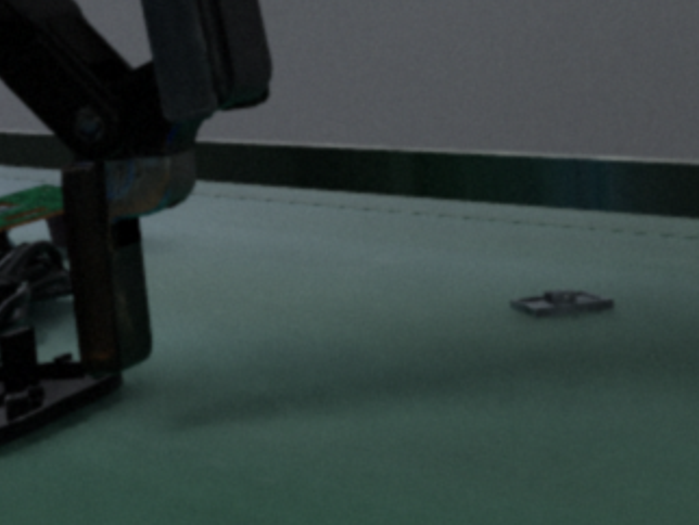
Camera distance of the small grey square plate at pixel 582,298? Use m.
0.683 meters
The spot at pixel 209,59 to the small grey square plate at pixel 582,298, how far? Use m.
0.164 meters
Depth reading at the spot at pixel 126,257? Use m.
0.566 meters
What's the depth of the black cable at pixel 22,263 in this frame? Use m.
0.761 meters
Range to the spot at pixel 122,100? Use m.
0.554 meters
Where along the depth axis is the spot at pixel 137,293, counting from the camera? Use m.
0.570 meters
Check whether the distance from the camera to the spot at pixel 153,18 is below 0.2 meters.
no
depth of the spot at pixel 124,283
Use m.
0.563 meters
